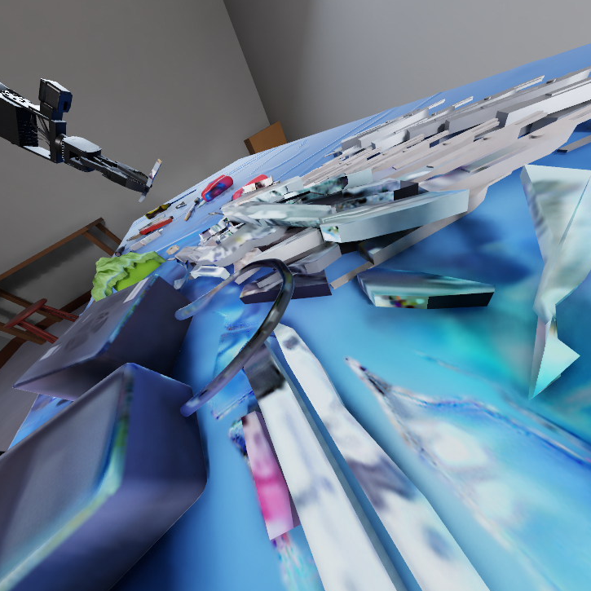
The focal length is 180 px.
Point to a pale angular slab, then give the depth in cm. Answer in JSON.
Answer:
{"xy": [571, 202], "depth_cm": 7.3}

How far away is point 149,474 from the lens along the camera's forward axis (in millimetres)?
66

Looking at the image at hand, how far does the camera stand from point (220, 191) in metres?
0.543

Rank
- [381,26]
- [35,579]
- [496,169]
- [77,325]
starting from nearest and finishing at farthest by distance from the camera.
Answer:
1. [35,579]
2. [496,169]
3. [77,325]
4. [381,26]

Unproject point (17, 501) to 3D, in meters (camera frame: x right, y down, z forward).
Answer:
(-0.092, 0.067, 0.064)

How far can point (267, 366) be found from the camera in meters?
0.095

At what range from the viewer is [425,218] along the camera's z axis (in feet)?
0.344

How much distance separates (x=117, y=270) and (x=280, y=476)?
35.6cm

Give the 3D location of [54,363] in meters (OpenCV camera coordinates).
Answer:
(-0.148, 0.041, 0.115)

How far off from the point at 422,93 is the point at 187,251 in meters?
1.891

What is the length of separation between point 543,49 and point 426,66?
1.744 feet

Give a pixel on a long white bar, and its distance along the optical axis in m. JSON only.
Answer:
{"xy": [347, 553], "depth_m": 0.051}

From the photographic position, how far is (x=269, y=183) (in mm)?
267

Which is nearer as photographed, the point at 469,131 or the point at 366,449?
the point at 366,449

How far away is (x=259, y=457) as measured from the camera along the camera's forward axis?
77 millimetres

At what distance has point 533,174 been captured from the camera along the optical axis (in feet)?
0.276

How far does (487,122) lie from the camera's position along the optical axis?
14.8cm

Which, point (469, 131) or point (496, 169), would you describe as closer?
point (496, 169)

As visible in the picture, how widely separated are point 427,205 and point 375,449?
0.119 metres
